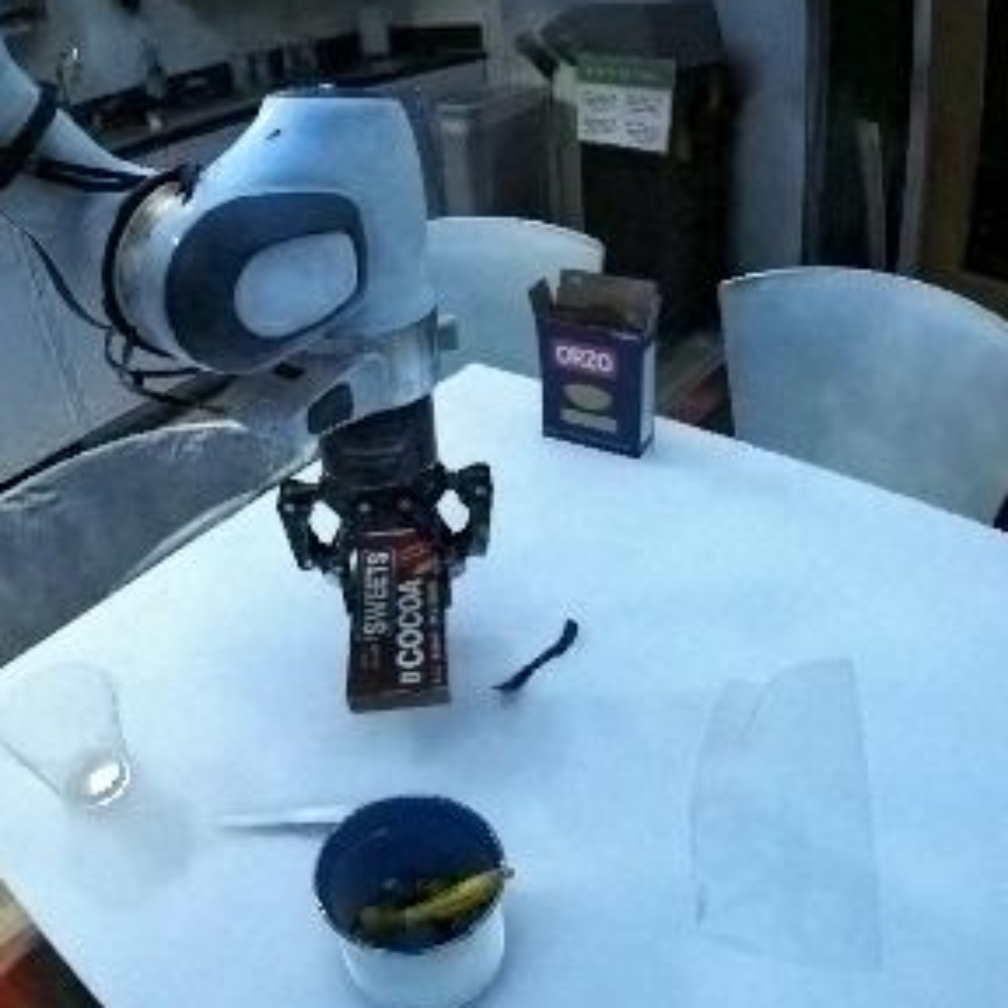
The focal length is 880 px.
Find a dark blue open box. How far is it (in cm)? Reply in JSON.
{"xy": [596, 358], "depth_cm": 81.5}
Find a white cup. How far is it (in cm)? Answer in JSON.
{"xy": [369, 855], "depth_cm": 46.7}
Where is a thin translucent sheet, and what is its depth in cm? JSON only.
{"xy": [782, 880], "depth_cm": 46.1}
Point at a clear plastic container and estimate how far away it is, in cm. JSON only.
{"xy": [64, 729], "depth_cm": 60.4}
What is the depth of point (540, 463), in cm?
86.4
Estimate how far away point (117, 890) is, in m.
0.517
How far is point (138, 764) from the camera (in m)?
0.606
